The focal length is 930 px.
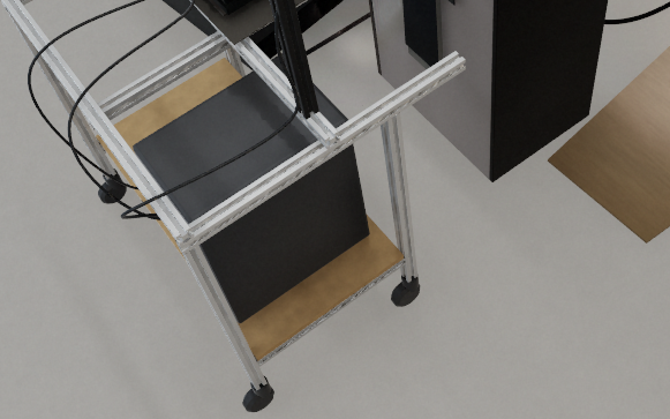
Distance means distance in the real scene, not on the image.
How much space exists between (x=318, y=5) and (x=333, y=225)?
0.716m

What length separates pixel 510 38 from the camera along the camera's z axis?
1.397 metres

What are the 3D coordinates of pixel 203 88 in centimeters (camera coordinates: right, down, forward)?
(-23.8, -21.9, 167.9)

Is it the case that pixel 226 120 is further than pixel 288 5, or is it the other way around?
pixel 226 120

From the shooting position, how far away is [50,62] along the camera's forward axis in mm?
1233

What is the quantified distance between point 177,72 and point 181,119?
6.4cm

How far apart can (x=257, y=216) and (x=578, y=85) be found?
702mm

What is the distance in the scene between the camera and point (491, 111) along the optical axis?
5.017 ft

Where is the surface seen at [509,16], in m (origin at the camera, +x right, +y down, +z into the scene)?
(0.254, -0.281, 1.354)

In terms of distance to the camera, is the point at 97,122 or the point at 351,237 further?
the point at 351,237

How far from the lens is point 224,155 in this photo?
3.982ft

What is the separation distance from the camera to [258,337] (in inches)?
55.19

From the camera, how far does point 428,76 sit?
46.17 inches

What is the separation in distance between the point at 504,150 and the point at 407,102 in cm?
51.6

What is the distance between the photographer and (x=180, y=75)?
4.067ft

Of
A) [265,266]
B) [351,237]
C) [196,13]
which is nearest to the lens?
[265,266]

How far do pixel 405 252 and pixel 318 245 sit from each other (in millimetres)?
143

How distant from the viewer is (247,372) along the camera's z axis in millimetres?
1398

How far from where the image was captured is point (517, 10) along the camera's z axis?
1.357m

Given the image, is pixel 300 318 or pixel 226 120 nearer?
pixel 226 120

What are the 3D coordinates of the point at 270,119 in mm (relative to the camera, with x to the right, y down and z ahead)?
(-86, -120, 1236)

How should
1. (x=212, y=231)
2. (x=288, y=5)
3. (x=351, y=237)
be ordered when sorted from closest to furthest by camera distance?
1. (x=288, y=5)
2. (x=212, y=231)
3. (x=351, y=237)

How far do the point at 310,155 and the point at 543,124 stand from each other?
0.670 m
